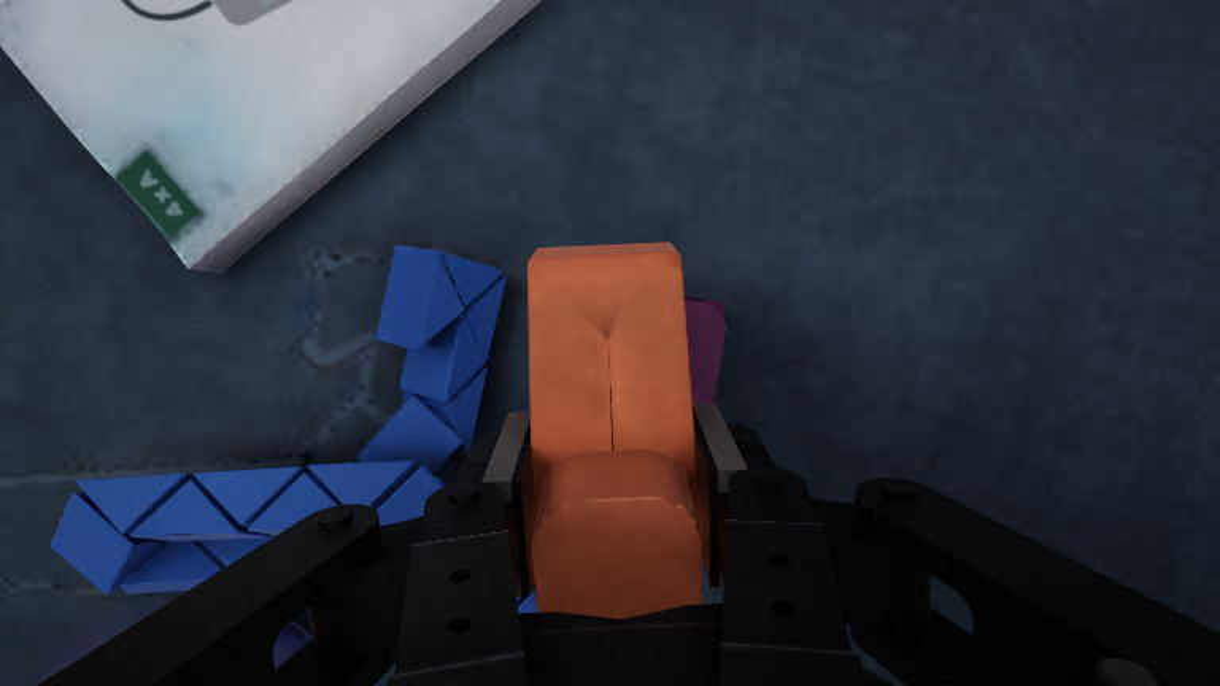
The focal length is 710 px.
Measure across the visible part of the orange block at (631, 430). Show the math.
True size ≈ 3.1 cm
Endpoints: (530, 435), (694, 428)
Size in the image = √((694 − 530)² + (435 − 428)²) = 164 px
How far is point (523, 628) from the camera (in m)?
0.083
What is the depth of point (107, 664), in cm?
7.7
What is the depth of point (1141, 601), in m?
0.079
